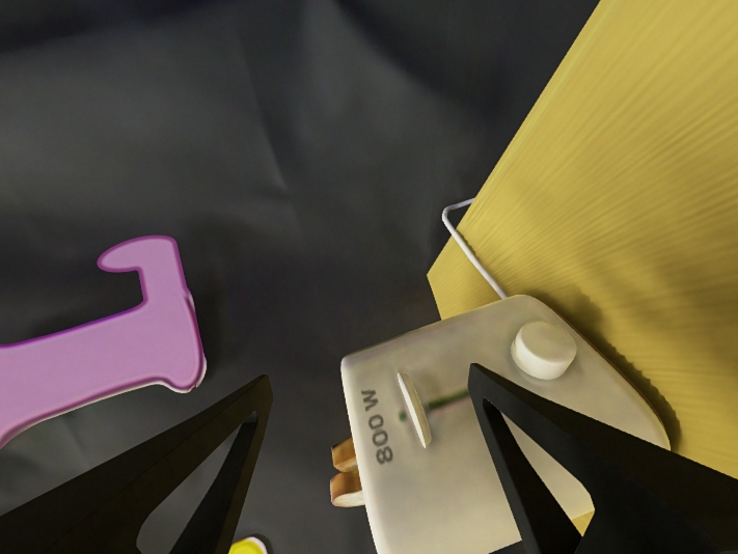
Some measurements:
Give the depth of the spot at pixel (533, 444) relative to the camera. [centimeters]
Approximately 11.3 centimetres.
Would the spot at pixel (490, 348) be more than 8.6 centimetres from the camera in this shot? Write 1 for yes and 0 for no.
1
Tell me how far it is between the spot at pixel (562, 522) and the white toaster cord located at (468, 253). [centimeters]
Close to 23.1 centimetres.
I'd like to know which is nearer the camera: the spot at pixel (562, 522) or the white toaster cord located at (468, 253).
The spot at pixel (562, 522) is the nearer one.
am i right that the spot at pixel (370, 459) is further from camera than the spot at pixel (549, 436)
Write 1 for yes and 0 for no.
1
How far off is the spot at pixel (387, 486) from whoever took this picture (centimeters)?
About 11.3 centimetres from the camera.
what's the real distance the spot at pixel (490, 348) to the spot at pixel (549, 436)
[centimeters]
They're about 9.9 centimetres apart.
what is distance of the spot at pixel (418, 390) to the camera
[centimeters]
The camera is 14.2 centimetres from the spot at pixel (418, 390).
